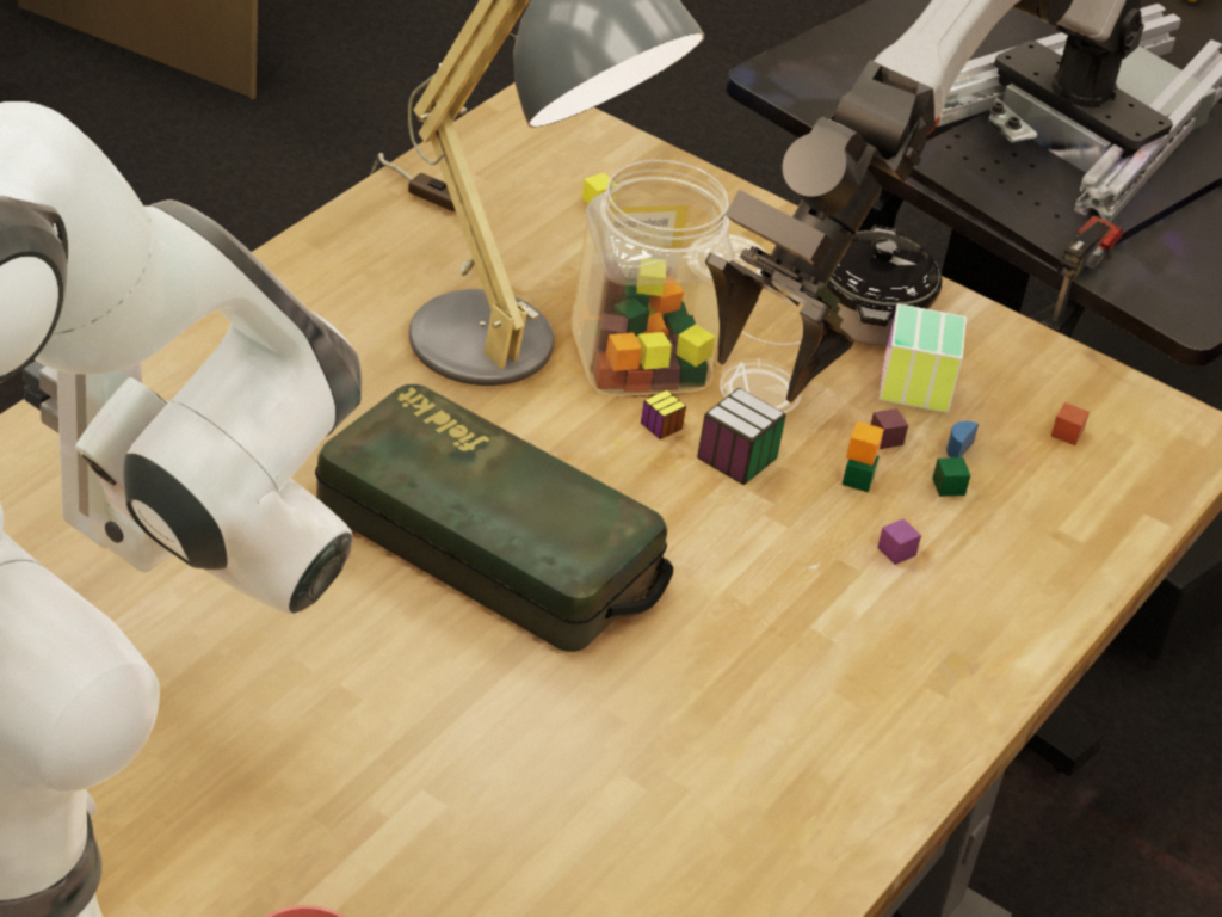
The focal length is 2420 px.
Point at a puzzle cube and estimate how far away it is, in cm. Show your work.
Pixel: (723, 443)
Edges: (720, 471), (761, 400)
Size in the image = √((761 - 720)² + (471 - 400)²) = 82 px
Real size ≈ 7.6 cm
Depth = focal length · real size / size in the image = 2420 · 7.6 / 82 = 224.3 cm
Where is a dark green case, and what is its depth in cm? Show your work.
Pixel: (481, 537)
Edges: (344, 428), (652, 606)
Size in the image = √((652 - 344)² + (606 - 428)²) = 356 px
Real size ≈ 31.1 cm
Depth = focal length · real size / size in the image = 2420 · 31.1 / 356 = 211.4 cm
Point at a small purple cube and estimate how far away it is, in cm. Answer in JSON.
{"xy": [899, 540], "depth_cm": 215.0}
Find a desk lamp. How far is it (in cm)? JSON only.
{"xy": [571, 60], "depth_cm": 190.1}
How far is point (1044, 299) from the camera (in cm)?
371.6
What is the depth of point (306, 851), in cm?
184.4
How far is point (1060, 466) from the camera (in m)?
2.295
